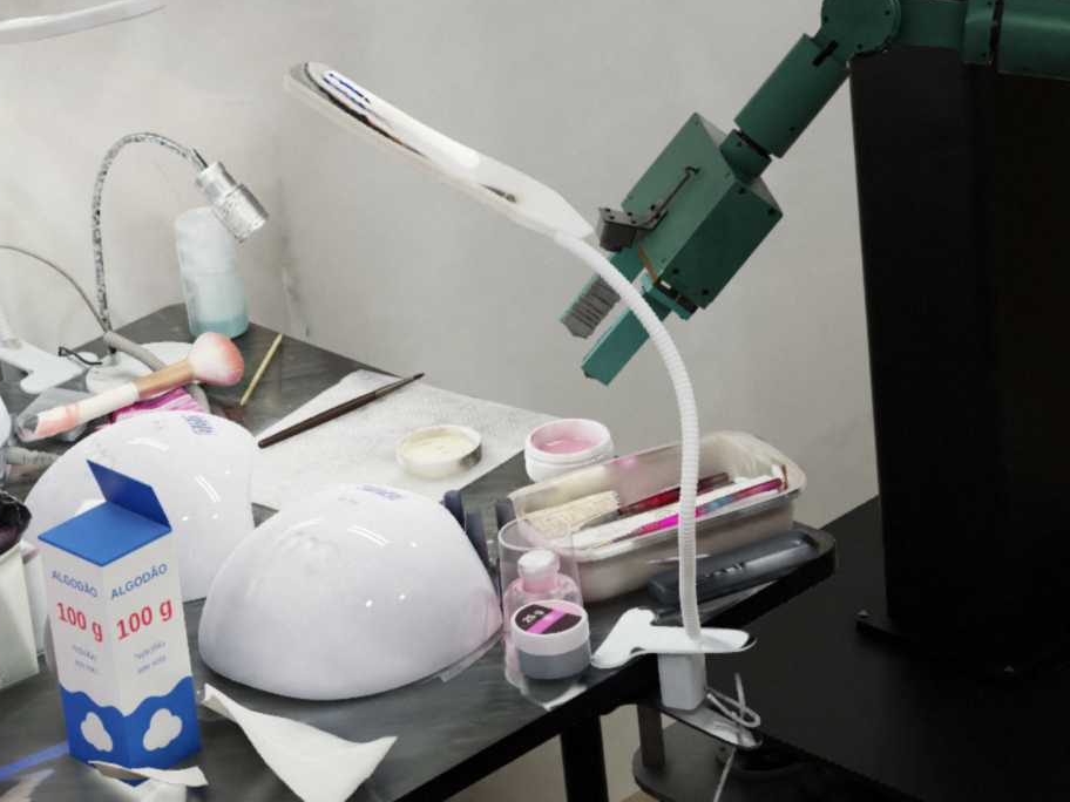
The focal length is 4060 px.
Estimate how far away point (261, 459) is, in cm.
302.9
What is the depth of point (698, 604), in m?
2.755
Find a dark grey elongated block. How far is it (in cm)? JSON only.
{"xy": [747, 555], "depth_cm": 278.6}
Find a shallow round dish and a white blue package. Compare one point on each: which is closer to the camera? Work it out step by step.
Shallow round dish: at (445, 443), depth: about 300.5 cm
White blue package: at (133, 569), depth: about 256.6 cm
Comparison: 256.6 < 300.5
Answer: white blue package
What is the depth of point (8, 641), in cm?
274.1
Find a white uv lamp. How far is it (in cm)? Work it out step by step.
Position in the image: (284, 602)
Opposite edges: (207, 665), (466, 536)
Apparent size = sqrt((466 - 207)^2 + (665 - 536)^2) = 289 px
Physical size: about 19.5 cm
Distance = focal length * physical size / apparent size = 4060 * 19.5 / 289 = 273.9 cm
